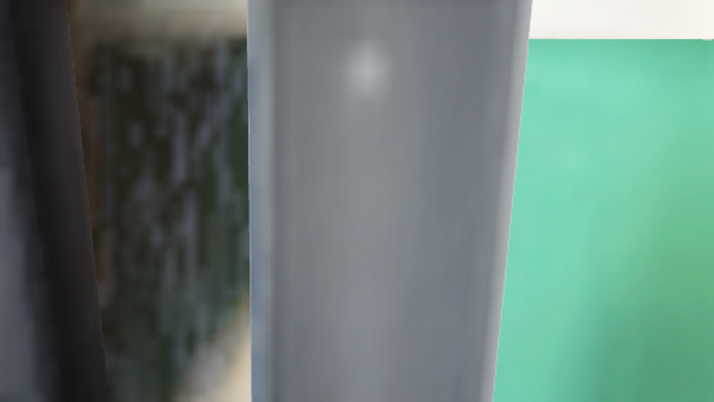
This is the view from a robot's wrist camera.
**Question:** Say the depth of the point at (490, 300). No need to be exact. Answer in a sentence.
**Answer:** In camera coordinates, the point at (490, 300) has a depth of 6cm.

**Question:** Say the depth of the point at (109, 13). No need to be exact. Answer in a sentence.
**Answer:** In camera coordinates, the point at (109, 13) has a depth of 11cm.

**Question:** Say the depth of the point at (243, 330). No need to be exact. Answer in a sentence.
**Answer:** In camera coordinates, the point at (243, 330) has a depth of 23cm.

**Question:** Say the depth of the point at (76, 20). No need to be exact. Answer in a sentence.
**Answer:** In camera coordinates, the point at (76, 20) has a depth of 9cm.

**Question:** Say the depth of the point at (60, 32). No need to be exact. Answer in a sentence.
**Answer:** In camera coordinates, the point at (60, 32) has a depth of 8cm.

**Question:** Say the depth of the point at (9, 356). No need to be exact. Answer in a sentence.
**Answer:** In camera coordinates, the point at (9, 356) has a depth of 8cm.

